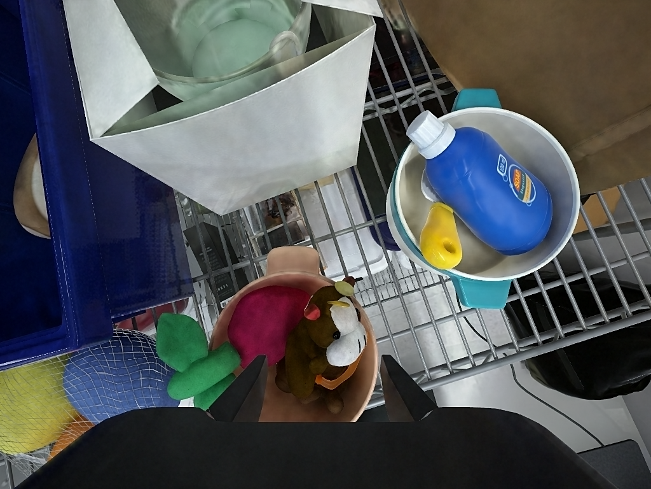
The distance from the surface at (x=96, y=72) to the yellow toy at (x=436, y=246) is 0.193m.
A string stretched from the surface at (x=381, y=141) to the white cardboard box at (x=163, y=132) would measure 0.583m.
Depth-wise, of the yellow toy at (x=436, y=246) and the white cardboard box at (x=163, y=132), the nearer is the white cardboard box.
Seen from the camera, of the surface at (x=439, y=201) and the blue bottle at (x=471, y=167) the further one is the surface at (x=439, y=201).
